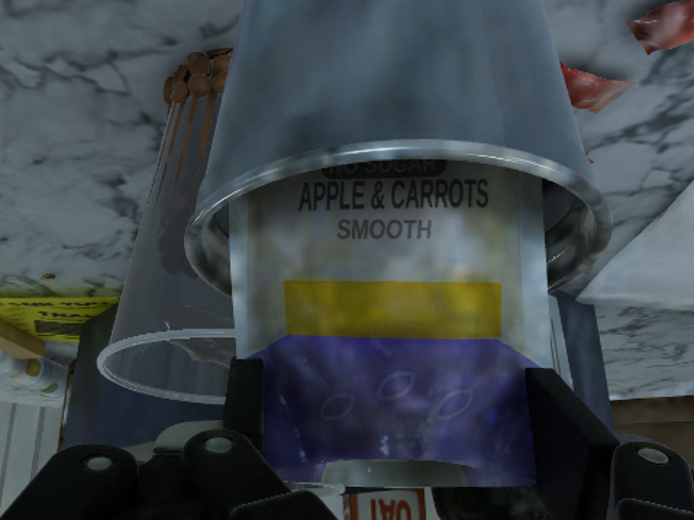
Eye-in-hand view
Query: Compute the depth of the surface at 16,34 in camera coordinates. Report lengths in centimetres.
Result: 27.9 centimetres
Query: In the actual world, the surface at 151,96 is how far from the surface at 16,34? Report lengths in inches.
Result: 2.4 inches
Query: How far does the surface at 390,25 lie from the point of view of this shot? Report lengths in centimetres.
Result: 14.7 centimetres
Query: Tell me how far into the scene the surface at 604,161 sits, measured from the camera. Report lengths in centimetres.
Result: 37.7 centimetres
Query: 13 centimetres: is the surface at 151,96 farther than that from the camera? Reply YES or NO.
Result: YES
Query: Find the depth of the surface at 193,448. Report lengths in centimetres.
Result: 11.6 centimetres
